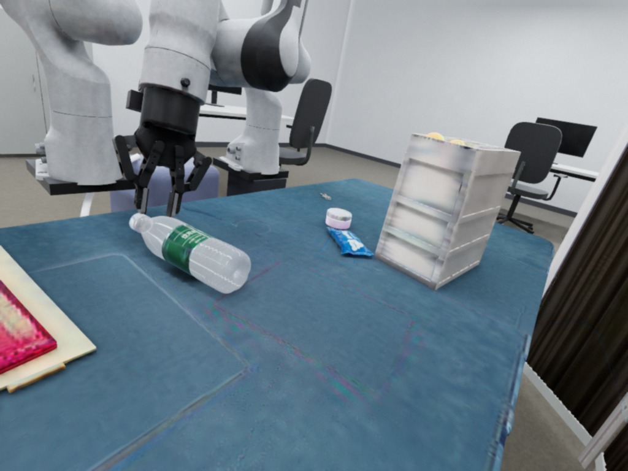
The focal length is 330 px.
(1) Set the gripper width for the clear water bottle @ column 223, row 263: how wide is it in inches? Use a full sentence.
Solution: To grasp the clear water bottle @ column 223, row 263, the gripper must open about 2.4 inches.
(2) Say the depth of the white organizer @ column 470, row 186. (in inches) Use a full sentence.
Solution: The white organizer @ column 470, row 186 is at a depth of 20.0 inches.
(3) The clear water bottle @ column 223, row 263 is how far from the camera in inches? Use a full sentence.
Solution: The clear water bottle @ column 223, row 263 has a depth from the camera of 17.0 inches.
